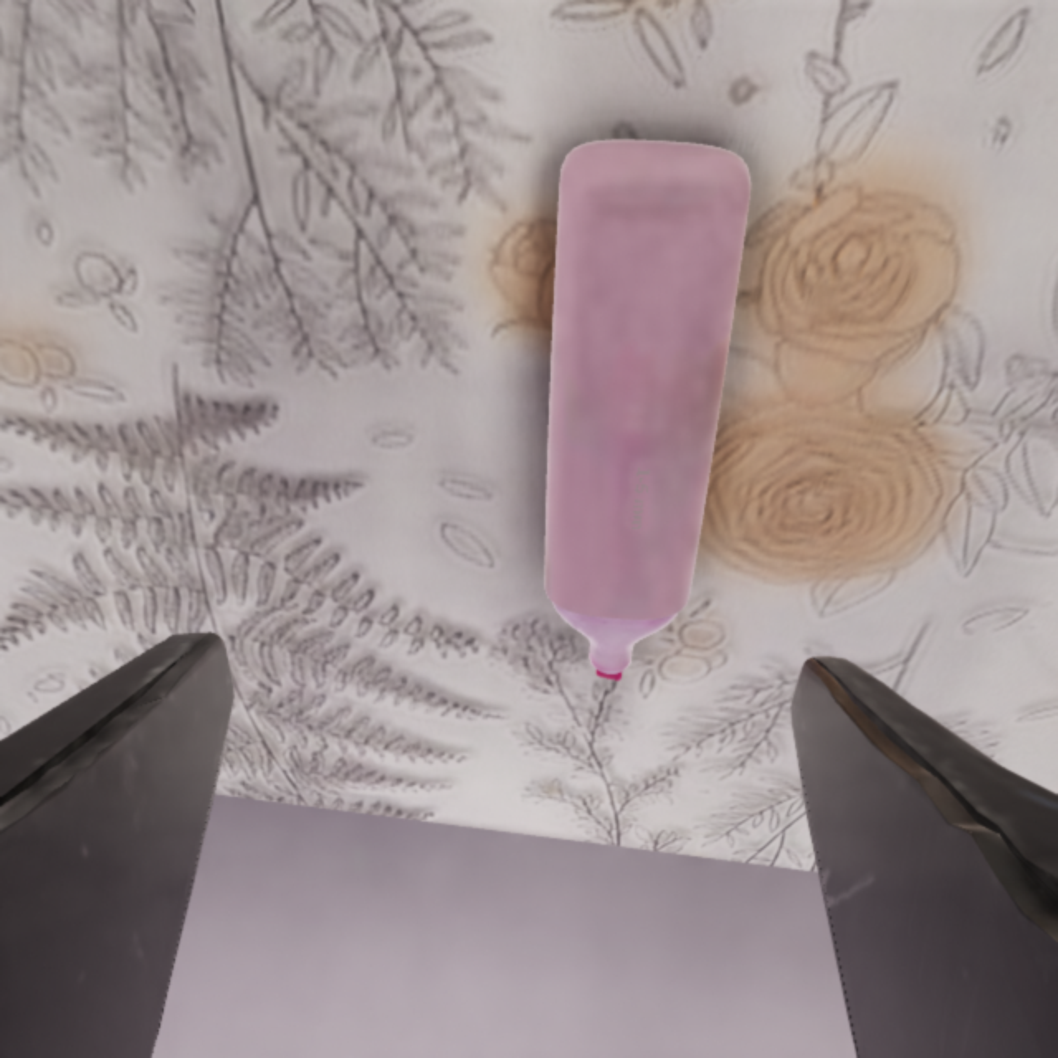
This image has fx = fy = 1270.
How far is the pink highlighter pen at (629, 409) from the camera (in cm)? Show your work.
Physical span ≈ 2.3 cm
Edge pixels: (549, 405), (718, 414)
Span in the image = √((718 - 549)² + (414 - 405)²) = 169 px
Distance from the camera = focal length · physical span / span in the image = 1270 · 2.3 / 169 = 17.3 cm
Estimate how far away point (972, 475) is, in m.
0.192
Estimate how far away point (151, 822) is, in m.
0.123
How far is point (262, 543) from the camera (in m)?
0.218
